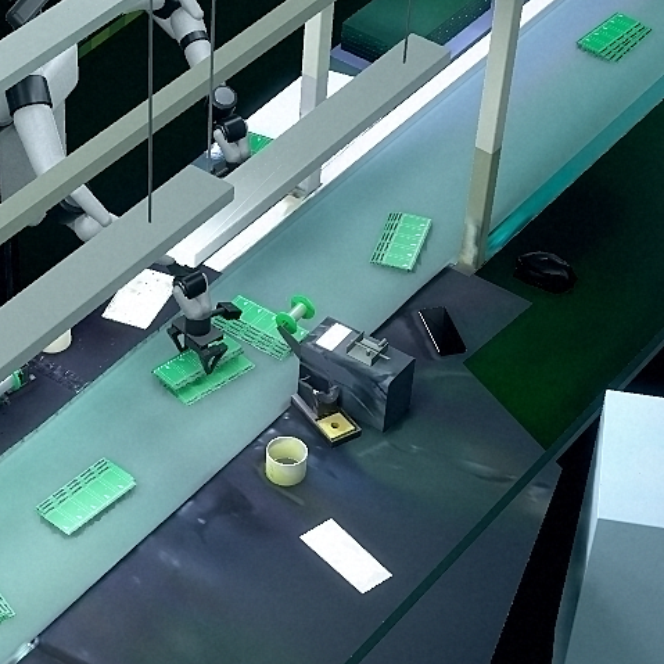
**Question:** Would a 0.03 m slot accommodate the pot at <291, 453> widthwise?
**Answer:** no

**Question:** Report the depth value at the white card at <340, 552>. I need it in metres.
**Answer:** 4.06 m

